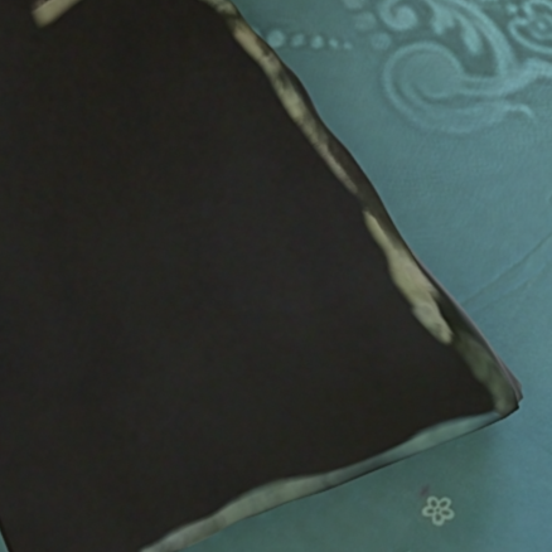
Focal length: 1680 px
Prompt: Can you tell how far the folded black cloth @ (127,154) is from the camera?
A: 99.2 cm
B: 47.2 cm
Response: A

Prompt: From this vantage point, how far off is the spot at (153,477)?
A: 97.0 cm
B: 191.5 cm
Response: A

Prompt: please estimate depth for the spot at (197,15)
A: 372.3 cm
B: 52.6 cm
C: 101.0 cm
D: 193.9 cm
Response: C

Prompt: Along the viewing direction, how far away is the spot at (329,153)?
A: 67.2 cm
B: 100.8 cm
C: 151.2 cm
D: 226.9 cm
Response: B

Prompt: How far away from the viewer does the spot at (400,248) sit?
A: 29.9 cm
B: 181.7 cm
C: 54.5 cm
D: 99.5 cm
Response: D

